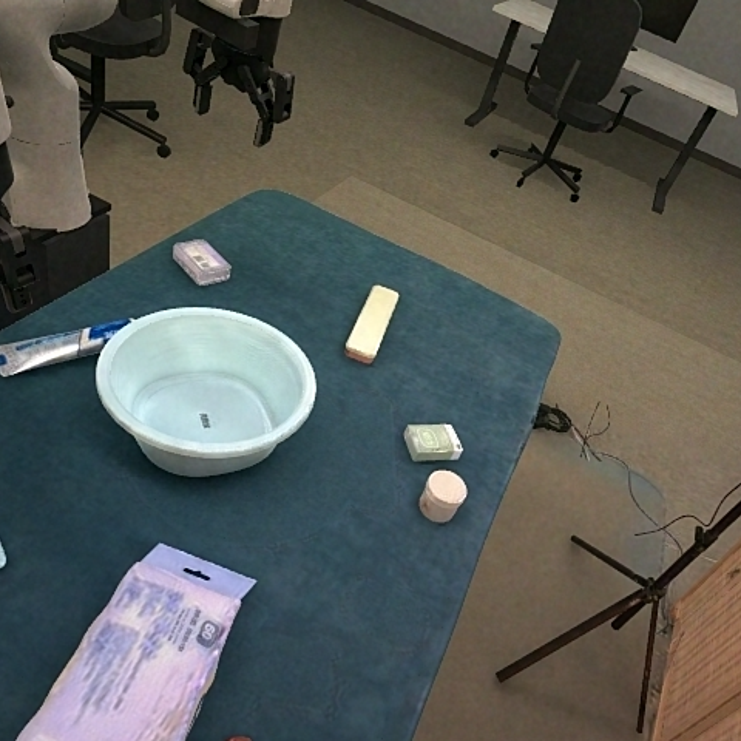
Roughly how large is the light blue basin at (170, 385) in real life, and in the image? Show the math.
Physical span ≈ 23.9 cm
Edges: (146, 315), (268, 453)
Span in pixels = √((268 − 146)² + (453 − 315)²) = 184 px
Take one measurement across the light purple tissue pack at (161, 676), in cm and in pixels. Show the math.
Physical span ≈ 11.7 cm
Edges: (88, 629), (201, 703)
Span in pixels = √((201 − 88)² + (703 − 629)²) = 135 px
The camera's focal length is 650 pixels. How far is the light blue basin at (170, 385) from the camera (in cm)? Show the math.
Distance = focal length × physical span / span in pixels = 650 × 23.9 / 184 = 84.4 cm
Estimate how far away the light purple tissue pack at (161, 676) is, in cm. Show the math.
Distance = focal length × physical span / span in pixels = 650 × 11.7 / 135 = 56.3 cm
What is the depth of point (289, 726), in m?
0.616
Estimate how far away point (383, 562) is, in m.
0.779
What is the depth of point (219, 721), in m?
0.601
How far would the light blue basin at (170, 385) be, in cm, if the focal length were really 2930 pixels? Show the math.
Distance = focal length × physical span / span in pixels = 2930 × 23.9 / 184 = 380.6 cm
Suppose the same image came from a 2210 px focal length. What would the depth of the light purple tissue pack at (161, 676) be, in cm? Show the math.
Distance = focal length × physical span / span in pixels = 2210 × 11.7 / 135 = 191.5 cm
